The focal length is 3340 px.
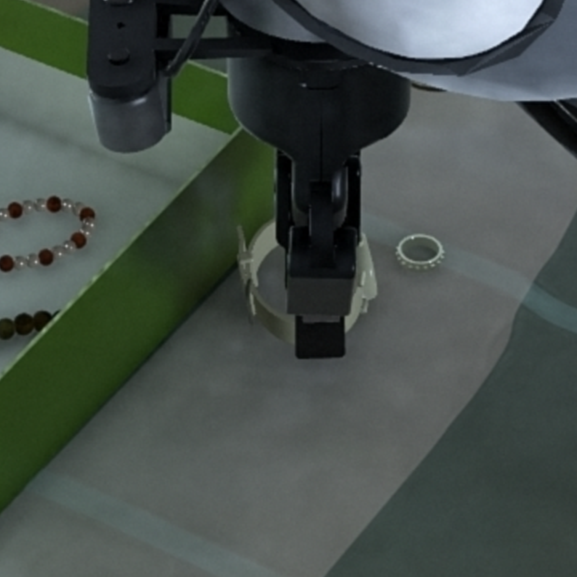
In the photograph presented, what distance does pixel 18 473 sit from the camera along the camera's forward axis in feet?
4.57

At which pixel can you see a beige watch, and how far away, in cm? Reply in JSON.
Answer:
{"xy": [266, 236], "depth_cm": 149.6}

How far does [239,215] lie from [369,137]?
6.37 inches

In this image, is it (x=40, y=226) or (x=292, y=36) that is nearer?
(x=292, y=36)

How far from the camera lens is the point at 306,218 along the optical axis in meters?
1.37

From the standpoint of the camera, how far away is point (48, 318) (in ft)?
4.81

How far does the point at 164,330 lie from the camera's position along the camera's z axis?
1.47m

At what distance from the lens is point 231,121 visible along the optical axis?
1.50 meters

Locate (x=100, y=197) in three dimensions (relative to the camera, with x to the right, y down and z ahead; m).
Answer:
(-0.086, -0.042, 1.537)

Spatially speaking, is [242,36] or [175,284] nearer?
[242,36]

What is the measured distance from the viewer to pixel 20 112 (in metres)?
1.57

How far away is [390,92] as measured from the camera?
1.34 metres

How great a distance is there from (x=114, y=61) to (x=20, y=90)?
27.3cm

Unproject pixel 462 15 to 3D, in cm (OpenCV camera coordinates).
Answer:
(3.1, -4.8, 59.3)

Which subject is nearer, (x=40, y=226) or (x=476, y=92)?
(x=476, y=92)

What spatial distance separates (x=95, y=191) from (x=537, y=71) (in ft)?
3.10

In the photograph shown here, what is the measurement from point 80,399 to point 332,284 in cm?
13.4

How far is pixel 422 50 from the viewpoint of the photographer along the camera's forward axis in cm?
60.8
